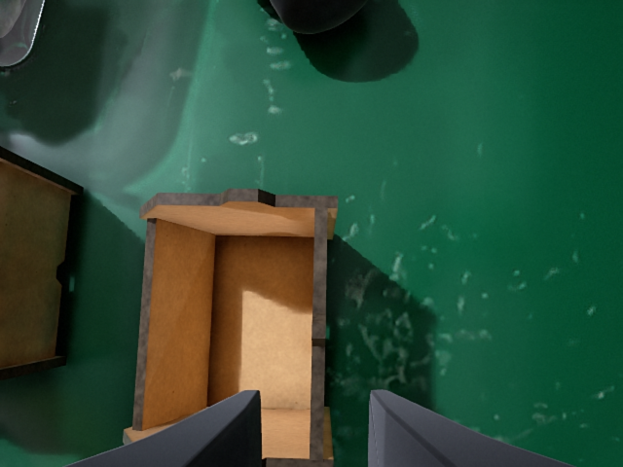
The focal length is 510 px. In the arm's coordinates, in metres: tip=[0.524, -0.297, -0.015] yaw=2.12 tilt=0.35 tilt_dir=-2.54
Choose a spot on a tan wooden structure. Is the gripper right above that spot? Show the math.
Tan wooden structure: pixel (174, 358)
Going straight down, the gripper lands at: (316, 398)
Offset right in the image ≈ -0.039 m
Offset up in the image ≈ 0.005 m
Image right, in the arm's axes = (cos(yaw), sin(yaw)) = (cos(2.12), sin(2.12)) = (-0.522, 0.853)
Image up, in the arm's axes = (-sin(yaw), cos(yaw)) = (-0.853, -0.522)
Move = offset right * image right + offset up * image up = -0.039 * (-0.522, 0.853) + 0.005 * (-0.853, -0.522) = (0.016, -0.036) m
Target = tip + move = (0.524, -0.297) + (0.016, -0.036) = (0.540, -0.333) m
Length of the move = sqrt(0.016^2 + (-0.036)^2) = 0.039 m
Lined up (within 0.02 m)? 0.039 >= 0.02, so no
